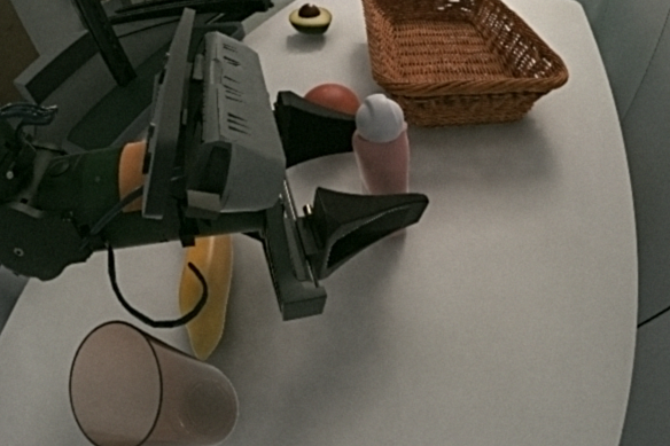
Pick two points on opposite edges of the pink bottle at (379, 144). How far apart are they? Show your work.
Actual size: about 3.3 cm
Endpoints: (353, 146), (408, 142)
Apparent size = sqrt((408 - 353)^2 + (146 - 142)^2) = 55 px
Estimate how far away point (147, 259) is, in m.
0.27
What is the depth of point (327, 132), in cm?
22.2
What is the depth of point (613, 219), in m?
0.25
